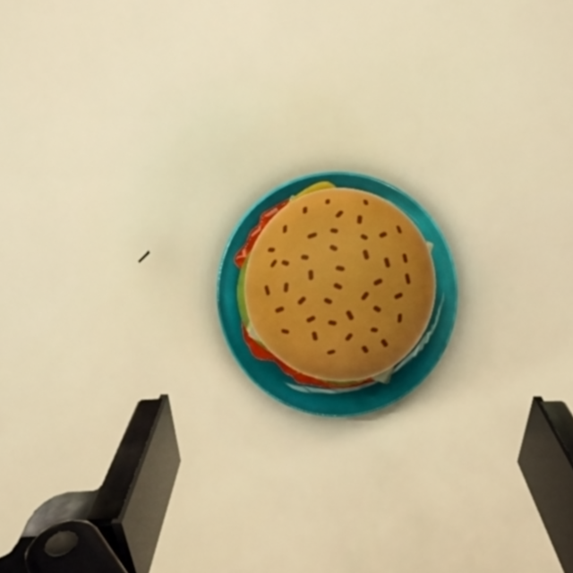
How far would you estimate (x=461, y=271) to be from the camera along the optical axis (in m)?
0.236

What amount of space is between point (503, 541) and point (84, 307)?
21.4cm

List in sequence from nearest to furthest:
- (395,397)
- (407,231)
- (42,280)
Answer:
(407,231) < (395,397) < (42,280)

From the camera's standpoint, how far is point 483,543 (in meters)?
0.237

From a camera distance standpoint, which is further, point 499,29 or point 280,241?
point 499,29

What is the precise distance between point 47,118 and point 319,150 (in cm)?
11.3

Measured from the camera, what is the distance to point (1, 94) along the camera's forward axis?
0.809ft

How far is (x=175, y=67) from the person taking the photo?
24.2 centimetres

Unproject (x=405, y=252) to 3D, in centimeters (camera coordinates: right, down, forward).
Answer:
(3.7, -1.0, 17.2)

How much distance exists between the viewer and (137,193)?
244 millimetres

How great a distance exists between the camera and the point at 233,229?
24.2 centimetres

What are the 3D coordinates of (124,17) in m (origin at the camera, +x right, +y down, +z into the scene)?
(-0.064, -0.107, 0.243)

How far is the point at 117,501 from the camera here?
10.1 centimetres

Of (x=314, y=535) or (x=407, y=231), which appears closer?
(x=407, y=231)

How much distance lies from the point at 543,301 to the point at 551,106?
0.080 meters

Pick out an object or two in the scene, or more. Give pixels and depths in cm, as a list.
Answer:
- toy hamburger (336, 258): 16.9 cm

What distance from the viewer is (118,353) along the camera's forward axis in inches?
9.68

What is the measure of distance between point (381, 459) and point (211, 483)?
0.077 metres
